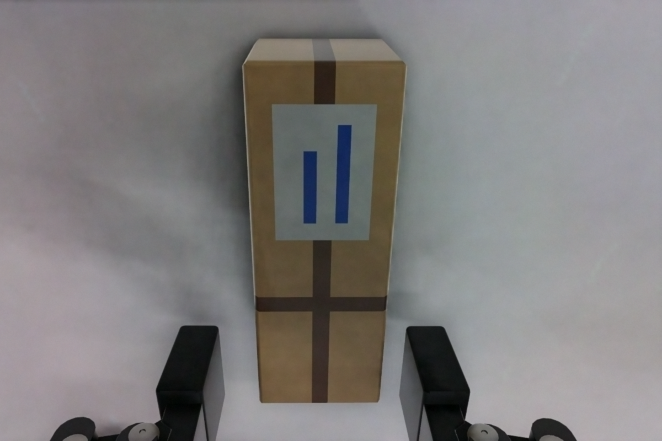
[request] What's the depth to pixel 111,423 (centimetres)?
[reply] 13.5 cm
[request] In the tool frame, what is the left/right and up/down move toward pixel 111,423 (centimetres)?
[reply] left by 5.1 cm, then down by 3.3 cm
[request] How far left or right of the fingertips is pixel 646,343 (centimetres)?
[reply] right by 7.9 cm
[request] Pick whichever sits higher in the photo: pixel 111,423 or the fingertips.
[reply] the fingertips
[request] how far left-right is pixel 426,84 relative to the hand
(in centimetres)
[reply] right by 2.1 cm
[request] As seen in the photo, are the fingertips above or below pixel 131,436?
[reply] above
